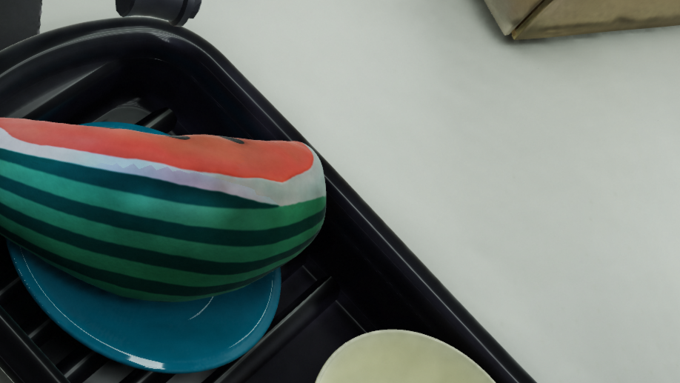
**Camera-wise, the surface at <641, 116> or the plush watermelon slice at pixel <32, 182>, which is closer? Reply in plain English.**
Between the surface at <641, 116> and the plush watermelon slice at pixel <32, 182>, the lens is nearest to the plush watermelon slice at pixel <32, 182>.

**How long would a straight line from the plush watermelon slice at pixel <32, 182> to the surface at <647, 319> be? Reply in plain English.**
Measured in 3D, the distance from the plush watermelon slice at pixel <32, 182> to the surface at <647, 319> is 278 mm.

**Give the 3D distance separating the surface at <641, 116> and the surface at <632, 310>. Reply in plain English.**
The surface at <641, 116> and the surface at <632, 310> sit about 110 mm from each other.

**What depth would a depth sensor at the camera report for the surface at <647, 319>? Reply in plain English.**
The distance from the camera to the surface at <647, 319> is 635 mm.

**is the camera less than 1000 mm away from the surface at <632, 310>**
Yep

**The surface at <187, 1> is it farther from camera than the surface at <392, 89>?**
Nope

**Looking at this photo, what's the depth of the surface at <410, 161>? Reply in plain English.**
From the lens, the surface at <410, 161> is about 620 mm away.

